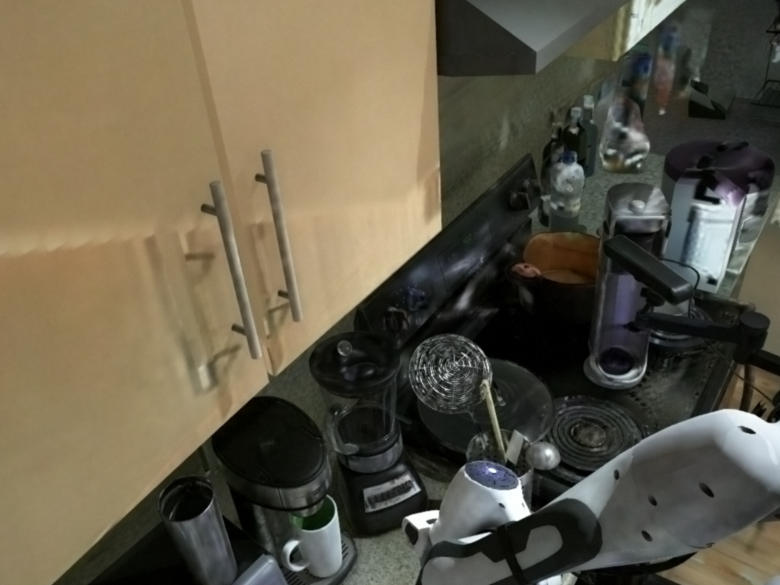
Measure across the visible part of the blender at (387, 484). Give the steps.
True size ≈ 16.0 cm
Edge pixels: (342, 499), (418, 475)
Size in pixels = √((418 - 342)² + (499 - 475)²) = 80 px
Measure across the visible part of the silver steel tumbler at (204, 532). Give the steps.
True size ≈ 7.4 cm
Edge pixels: (175, 546), (224, 523)
Size in pixels = √((224 - 175)² + (546 - 523)²) = 54 px
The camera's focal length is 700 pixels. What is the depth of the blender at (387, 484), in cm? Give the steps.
Distance from the camera = focal length × true size / size in pixels = 700 × 16.0 / 80 = 140.0 cm
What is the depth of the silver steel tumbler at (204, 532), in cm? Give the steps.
Distance from the camera = focal length × true size / size in pixels = 700 × 7.4 / 54 = 95.9 cm
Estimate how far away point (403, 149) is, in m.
0.951
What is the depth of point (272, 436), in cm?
114.9
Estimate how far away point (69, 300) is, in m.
0.598
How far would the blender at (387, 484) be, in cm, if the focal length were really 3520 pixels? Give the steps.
Distance from the camera = focal length × true size / size in pixels = 3520 × 16.0 / 80 = 704.0 cm
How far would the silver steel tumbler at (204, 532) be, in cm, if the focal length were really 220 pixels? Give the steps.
Distance from the camera = focal length × true size / size in pixels = 220 × 7.4 / 54 = 30.1 cm
